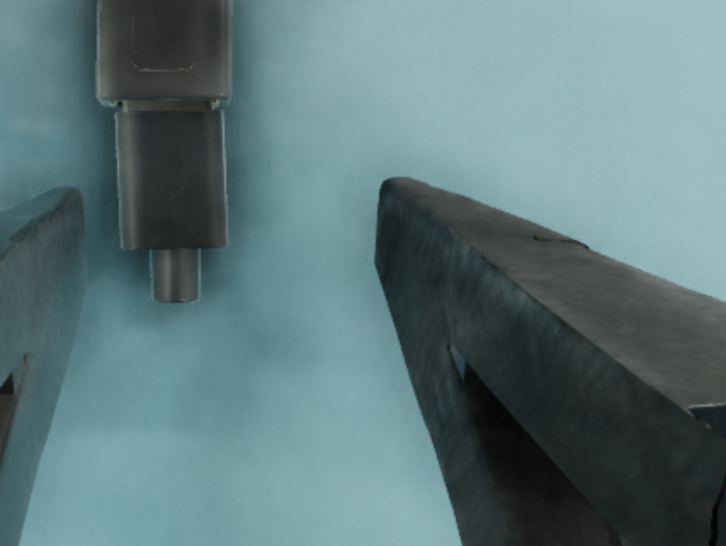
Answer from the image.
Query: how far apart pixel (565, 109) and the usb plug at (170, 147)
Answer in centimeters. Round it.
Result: 6
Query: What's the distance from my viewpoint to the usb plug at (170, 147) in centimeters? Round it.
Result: 11
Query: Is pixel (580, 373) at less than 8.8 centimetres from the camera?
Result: yes
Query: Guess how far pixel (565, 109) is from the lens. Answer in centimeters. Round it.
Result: 13
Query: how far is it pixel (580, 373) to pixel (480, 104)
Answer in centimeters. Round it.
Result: 7
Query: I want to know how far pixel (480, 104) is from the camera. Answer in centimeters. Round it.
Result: 13
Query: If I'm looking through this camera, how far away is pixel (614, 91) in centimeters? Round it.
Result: 13
